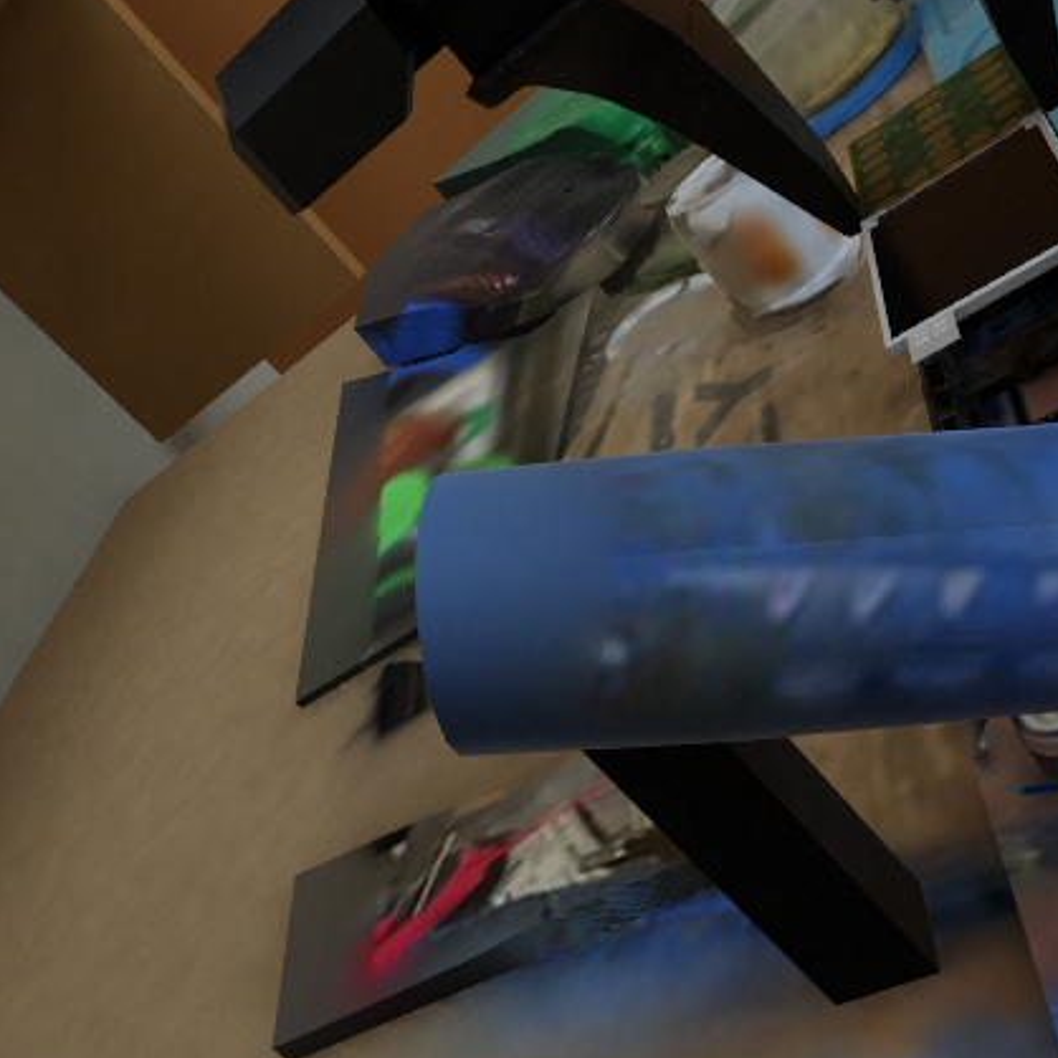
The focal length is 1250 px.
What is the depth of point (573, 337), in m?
0.421
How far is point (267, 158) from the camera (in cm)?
22.4
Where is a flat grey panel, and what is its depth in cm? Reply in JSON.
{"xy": [429, 436], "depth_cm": 46.0}
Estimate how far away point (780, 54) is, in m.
0.395
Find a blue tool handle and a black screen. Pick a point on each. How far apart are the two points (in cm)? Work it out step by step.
Blue tool handle: at (763, 553), depth ≈ 11.2 cm
Black screen: at (958, 259), depth ≈ 19.1 cm
Difference across the image ≈ 7.1 cm
Depth difference = 19.1 - 11.2 = 7.9 cm
Distance = sqrt(difference across the image^2 + depth difference^2) = sqrt(7.1^2 + 7.9^2) = 10.6 cm
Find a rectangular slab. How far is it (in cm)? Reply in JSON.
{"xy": [469, 869], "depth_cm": 24.5}
